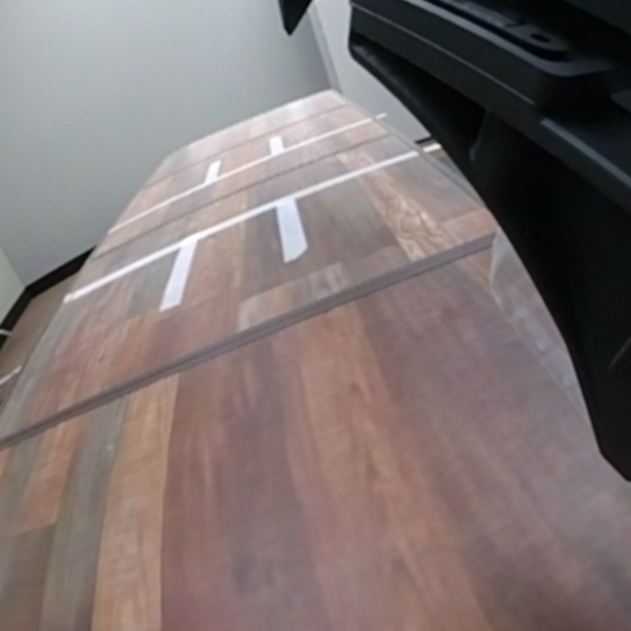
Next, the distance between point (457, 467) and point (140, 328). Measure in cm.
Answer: around 38.2 cm
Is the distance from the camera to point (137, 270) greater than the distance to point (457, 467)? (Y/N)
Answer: Y
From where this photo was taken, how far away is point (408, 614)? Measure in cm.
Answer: around 17.5 cm
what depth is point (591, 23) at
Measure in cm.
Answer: around 7.2 cm
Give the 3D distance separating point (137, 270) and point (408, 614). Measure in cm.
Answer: around 59.2 cm
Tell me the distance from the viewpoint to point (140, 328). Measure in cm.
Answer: around 50.1 cm
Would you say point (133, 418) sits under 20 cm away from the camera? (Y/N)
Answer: N
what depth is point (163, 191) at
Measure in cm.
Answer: around 105.8 cm
